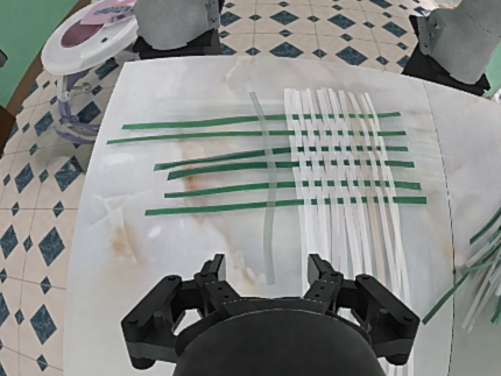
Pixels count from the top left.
The arm's lateral step to align the jaws with the point at column 171, row 122 is 14 centimeters left.
The side of the gripper that the point at column 216, row 208 is on is the left.
To reach the point at column 225, row 134, the hand has to go left.
To face the translucent plastic strip located at column 268, row 271 head-on, the arm should shift in its camera frame down.
In the end effector's frame, the point at column 225, row 134's up/down displacement from the approach line is 11 centimeters up.
Counting only the direction the gripper points, the translucent plastic strip located at column 268, row 271 is ahead of the jaw tips by 12 centimeters.
